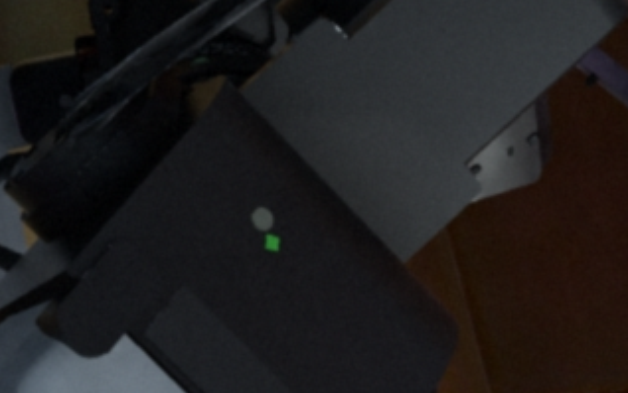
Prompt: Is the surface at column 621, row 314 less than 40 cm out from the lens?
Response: No.

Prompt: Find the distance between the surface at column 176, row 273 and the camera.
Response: About 30.4 cm.

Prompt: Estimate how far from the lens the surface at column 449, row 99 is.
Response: The surface at column 449, row 99 sits about 36.7 cm away.

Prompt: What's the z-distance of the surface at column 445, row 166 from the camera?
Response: It's about 37.0 cm away.

